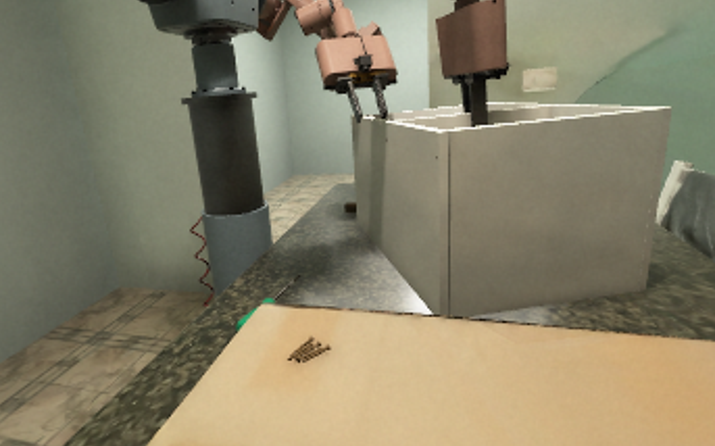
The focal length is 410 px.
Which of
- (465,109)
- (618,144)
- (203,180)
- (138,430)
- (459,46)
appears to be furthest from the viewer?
(203,180)

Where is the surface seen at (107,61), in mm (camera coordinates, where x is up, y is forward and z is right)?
(855, 1993, -1326)

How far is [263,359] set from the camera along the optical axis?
37.8cm

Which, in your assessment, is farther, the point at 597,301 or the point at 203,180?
the point at 203,180

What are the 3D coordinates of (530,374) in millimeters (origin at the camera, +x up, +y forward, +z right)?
(-120, 355, 135)

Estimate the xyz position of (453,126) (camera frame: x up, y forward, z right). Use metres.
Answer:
(0.162, 0.701, 0.154)

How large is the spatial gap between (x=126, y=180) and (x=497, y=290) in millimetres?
2248

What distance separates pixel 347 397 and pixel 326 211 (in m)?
0.779

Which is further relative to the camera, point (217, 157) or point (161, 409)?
point (217, 157)

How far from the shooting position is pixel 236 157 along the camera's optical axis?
950mm

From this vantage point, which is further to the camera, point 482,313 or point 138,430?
point 482,313

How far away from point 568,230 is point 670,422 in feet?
0.986

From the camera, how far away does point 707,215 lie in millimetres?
897

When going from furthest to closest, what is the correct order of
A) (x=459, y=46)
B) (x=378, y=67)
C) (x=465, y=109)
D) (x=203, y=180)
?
(x=203, y=180) > (x=378, y=67) > (x=465, y=109) > (x=459, y=46)

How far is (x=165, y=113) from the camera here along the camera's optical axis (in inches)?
79.78

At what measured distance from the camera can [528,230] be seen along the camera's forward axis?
560 mm

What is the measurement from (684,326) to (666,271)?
6.43 inches

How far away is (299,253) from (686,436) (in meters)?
0.622

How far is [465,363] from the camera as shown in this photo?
0.368m

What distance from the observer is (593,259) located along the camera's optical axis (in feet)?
1.960

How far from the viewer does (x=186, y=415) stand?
313mm

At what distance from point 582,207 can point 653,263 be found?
245 mm

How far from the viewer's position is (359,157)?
0.879 m
